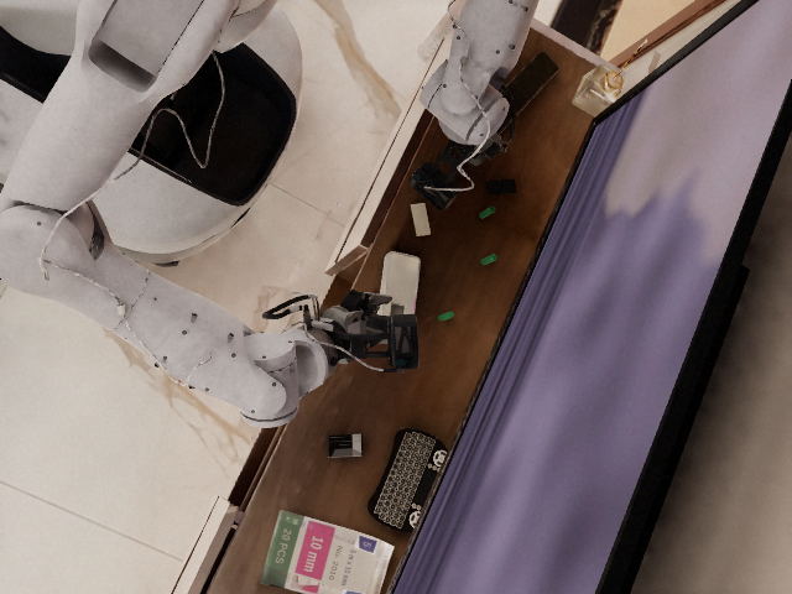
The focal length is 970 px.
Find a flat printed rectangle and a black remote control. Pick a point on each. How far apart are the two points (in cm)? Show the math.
Flat printed rectangle: pixel (293, 564), depth ≈ 137.9 cm
Black remote control: pixel (530, 79), depth ≈ 157.5 cm
Offset across the image ≈ 81.5 cm
Depth offset = 157.5 - 137.9 = 19.6 cm
Total distance = sqrt(offset across the image^2 + depth offset^2) = sqrt(81.5^2 + 19.6^2) = 83.8 cm
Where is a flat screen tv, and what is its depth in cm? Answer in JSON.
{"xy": [619, 361], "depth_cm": 90.4}
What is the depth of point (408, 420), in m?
1.46
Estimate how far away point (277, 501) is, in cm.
138.8
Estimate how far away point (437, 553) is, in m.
1.14
